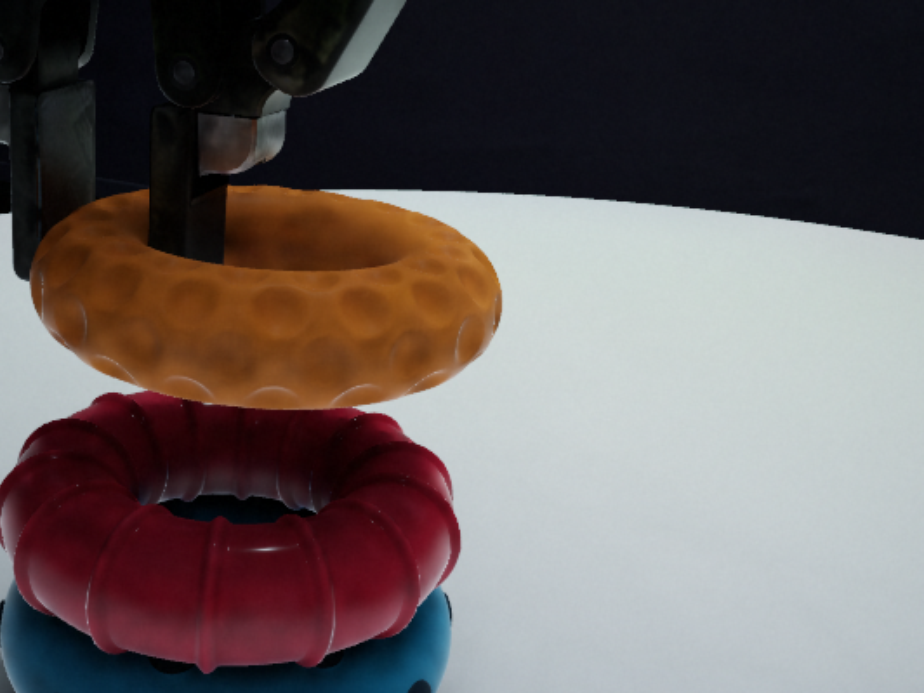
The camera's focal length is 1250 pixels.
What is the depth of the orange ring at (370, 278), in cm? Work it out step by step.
True span ≈ 8.3 cm
Opposite edges: (31, 297), (501, 297)
Apparent span = 501 - 31 = 470 px
Depth = focal length · true span / apparent span = 1250 · 8.3 / 470 = 22.1 cm
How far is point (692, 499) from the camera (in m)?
0.383
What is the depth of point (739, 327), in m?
0.551
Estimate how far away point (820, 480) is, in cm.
40.5
